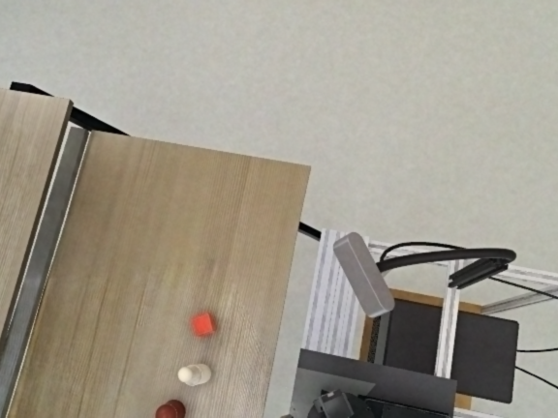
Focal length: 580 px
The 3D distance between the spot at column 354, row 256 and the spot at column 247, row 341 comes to 15.4 inches.
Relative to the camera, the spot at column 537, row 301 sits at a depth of 45.3 inches.
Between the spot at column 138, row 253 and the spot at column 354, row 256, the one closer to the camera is the spot at column 354, row 256.
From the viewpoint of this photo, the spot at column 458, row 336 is 46.1 inches away.
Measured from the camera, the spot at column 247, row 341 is 37.0 inches away.
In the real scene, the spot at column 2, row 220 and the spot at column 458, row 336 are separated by 34.0 inches, point to point.
